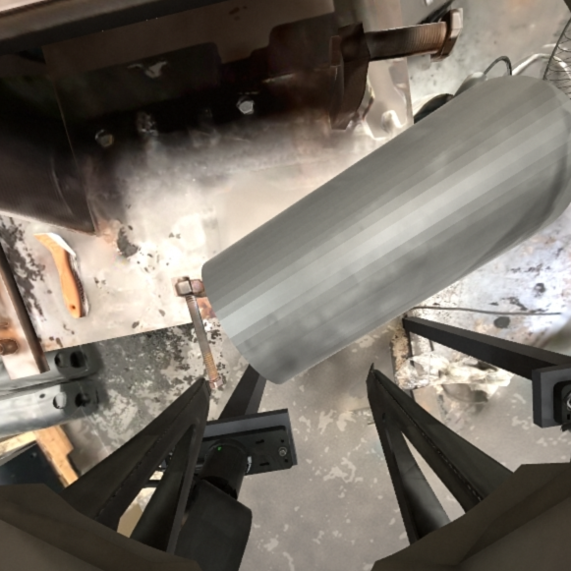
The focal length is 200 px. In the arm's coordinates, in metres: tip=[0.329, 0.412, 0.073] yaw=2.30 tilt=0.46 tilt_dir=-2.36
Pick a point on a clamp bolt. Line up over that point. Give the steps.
Clamp bolt: pixel (413, 36)
Where the gripper would land: (291, 343)
Gap right in the image ~ 0.123 m
Gap up in the image ~ 0.288 m
Image right, in the arm's axes = (cos(yaw), sin(yaw)) = (cos(2.30), sin(2.30)) = (-0.666, 0.746)
Image up, in the arm's axes = (-sin(yaw), cos(yaw)) = (-0.746, -0.666)
Move = gap right * image right + gap up * image up = 0.123 * (-0.666, 0.746) + 0.288 * (-0.746, -0.666) = (-0.297, -0.100) m
Goal = tip + move = (0.329, 0.412) + (-0.297, -0.100) = (0.032, 0.312) m
Length of the move = sqrt((-0.297)**2 + (-0.100)**2) = 0.313 m
Lined up before the move (within 0.02 m)? 0.313 >= 0.02, so no
